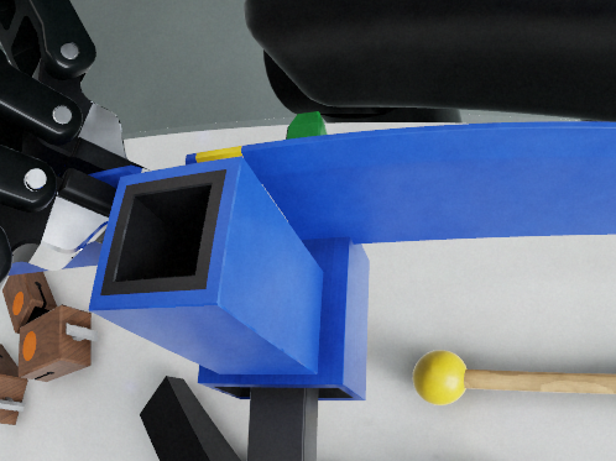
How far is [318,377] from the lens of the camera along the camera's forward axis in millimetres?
119

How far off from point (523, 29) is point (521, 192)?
152 millimetres

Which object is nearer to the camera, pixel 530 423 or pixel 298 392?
pixel 298 392

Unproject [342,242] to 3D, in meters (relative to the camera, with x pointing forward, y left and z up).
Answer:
(0.134, -0.009, -0.003)

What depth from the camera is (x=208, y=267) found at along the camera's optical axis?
0.261ft

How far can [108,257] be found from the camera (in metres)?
0.088

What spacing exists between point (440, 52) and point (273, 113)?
4.071 ft

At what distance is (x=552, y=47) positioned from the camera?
0.220 metres

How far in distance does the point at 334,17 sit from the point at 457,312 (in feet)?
0.558

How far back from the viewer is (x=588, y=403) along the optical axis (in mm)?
178

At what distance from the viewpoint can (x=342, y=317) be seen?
0.124 meters

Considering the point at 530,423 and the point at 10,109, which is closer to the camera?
the point at 10,109

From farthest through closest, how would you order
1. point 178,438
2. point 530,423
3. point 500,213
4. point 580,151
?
point 178,438 → point 530,423 → point 500,213 → point 580,151

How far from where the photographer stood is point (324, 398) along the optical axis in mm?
139

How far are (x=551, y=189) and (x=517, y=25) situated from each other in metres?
0.152

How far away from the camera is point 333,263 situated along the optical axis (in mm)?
132

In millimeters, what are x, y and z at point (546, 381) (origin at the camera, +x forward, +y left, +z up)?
(178, -93, -58)
